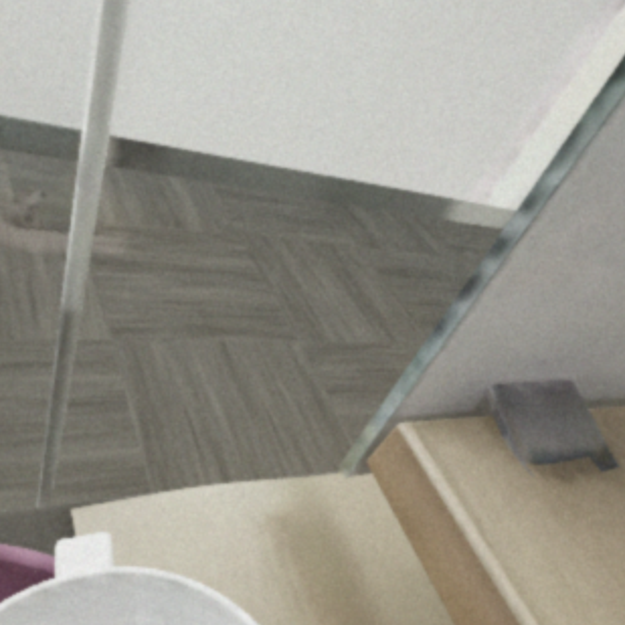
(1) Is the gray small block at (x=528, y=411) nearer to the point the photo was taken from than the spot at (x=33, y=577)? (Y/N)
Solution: N
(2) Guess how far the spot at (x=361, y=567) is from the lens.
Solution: Approx. 30.7 centimeters
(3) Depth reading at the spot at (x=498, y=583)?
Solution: Approx. 16.7 centimeters
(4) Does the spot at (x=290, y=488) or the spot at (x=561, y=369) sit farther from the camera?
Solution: The spot at (x=290, y=488)
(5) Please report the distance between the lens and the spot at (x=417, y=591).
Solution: Approx. 31.1 centimeters
